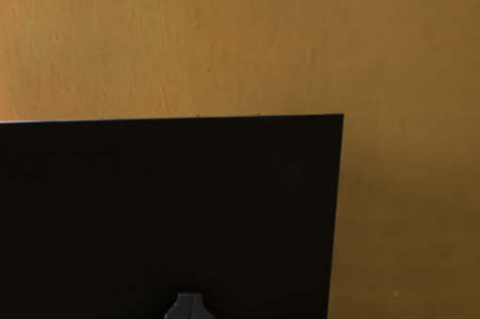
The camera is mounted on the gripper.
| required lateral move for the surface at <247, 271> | Right. |
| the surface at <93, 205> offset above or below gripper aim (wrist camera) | 4 cm up. |
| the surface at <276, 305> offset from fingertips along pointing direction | 1 cm. |
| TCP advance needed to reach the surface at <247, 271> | 1 cm. |
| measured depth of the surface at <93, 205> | 11 cm. |
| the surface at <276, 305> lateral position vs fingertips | 3 cm right. |
